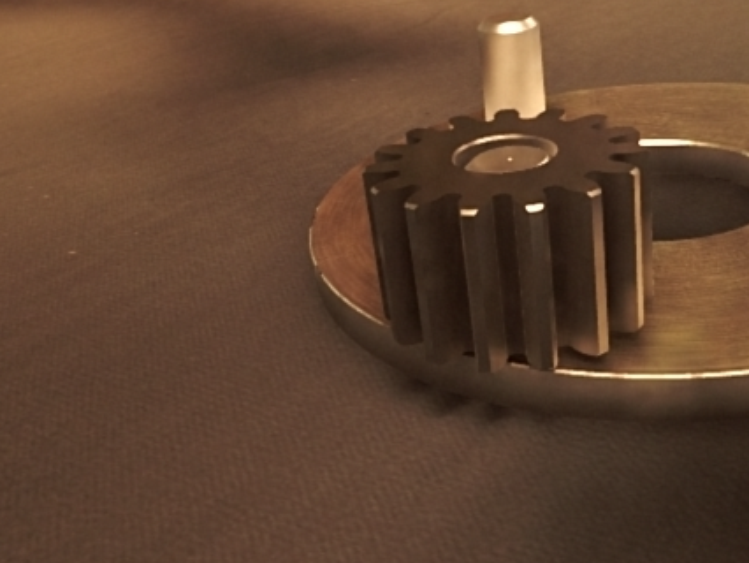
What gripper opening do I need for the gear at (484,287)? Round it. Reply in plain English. To fit around the gear at (484,287), the fingers should spread 4 centimetres.
